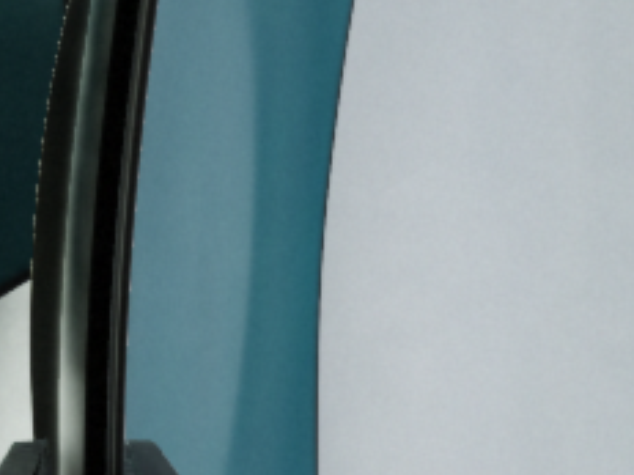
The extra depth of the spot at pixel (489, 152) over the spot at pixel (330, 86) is 17 centimeters.
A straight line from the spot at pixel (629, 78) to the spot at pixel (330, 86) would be 17 centimeters long.
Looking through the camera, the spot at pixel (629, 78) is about 43 centimeters away.
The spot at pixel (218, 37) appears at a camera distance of 21 centimeters.
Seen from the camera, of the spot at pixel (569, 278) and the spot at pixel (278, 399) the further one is the spot at pixel (569, 278).
